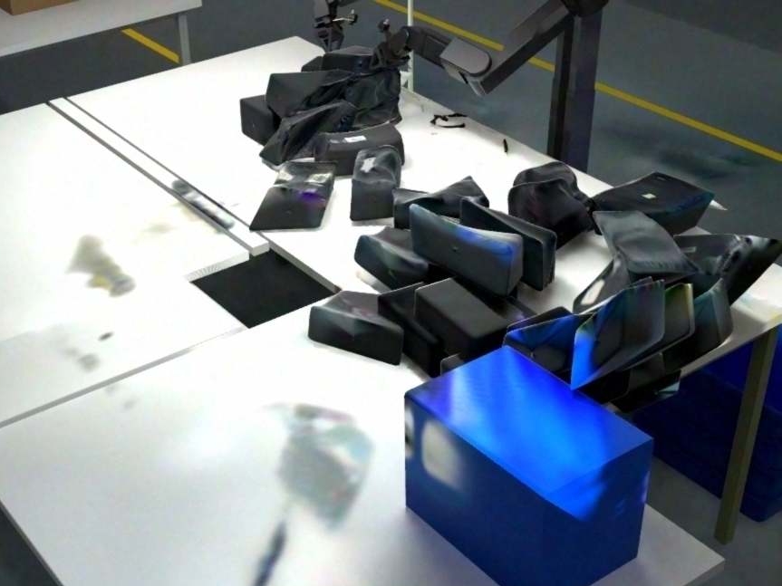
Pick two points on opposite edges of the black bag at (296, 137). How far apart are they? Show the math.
True size ≈ 29.8 cm
Edges: (262, 149), (354, 119)
Size in pixels = √((354 − 262)² + (149 − 119)²) = 97 px
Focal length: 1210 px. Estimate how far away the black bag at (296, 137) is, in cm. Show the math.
Depth = focal length × true size ÷ size in pixels = 1210 × 29.8 ÷ 97 = 371.7 cm
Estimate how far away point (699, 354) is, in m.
2.517
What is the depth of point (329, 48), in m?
3.906
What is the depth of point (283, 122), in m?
3.653
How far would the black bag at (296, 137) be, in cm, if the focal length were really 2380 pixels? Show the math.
Depth = focal length × true size ÷ size in pixels = 2380 × 29.8 ÷ 97 = 731.2 cm
